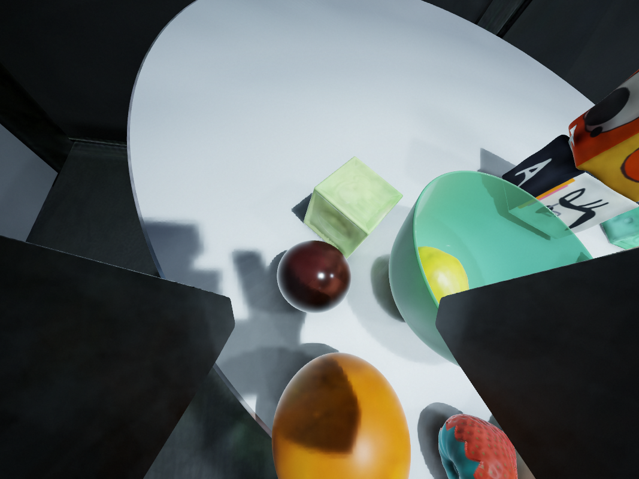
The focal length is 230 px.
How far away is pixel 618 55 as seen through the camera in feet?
2.460

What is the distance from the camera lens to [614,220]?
12.38 inches

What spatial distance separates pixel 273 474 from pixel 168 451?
0.305 metres

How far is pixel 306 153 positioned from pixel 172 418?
246 mm

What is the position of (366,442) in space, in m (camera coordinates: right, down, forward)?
(0.020, 0.083, 0.092)

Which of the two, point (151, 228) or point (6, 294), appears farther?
point (151, 228)

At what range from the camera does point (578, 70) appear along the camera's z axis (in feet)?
2.588

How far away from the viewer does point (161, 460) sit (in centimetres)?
64.7

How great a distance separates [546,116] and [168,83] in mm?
680

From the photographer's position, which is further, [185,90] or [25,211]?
[25,211]

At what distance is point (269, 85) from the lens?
0.293 meters

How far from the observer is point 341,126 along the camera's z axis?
290 mm

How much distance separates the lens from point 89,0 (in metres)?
0.613

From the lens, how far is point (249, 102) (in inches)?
10.68

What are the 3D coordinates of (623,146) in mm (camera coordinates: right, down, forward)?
(270, -82, 186)

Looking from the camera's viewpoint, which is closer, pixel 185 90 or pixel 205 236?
pixel 205 236

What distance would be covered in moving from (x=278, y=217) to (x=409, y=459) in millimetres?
182
